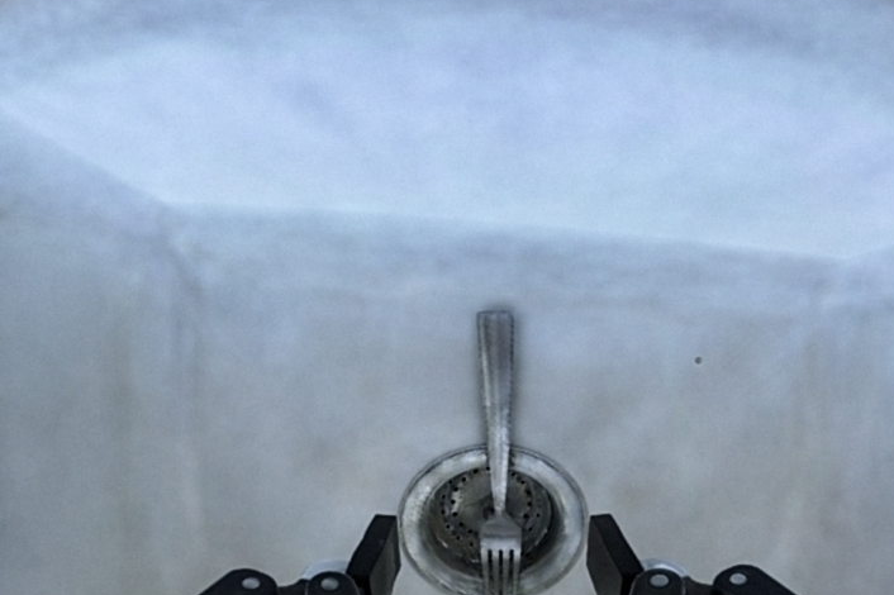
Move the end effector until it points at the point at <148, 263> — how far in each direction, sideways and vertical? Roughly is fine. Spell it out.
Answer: Left by nine inches, up by four inches.
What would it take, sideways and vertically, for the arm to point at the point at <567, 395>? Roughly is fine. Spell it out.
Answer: Right by two inches, up by one inch.
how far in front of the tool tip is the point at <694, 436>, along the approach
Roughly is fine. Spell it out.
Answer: Four inches.
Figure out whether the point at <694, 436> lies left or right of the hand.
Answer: Right.
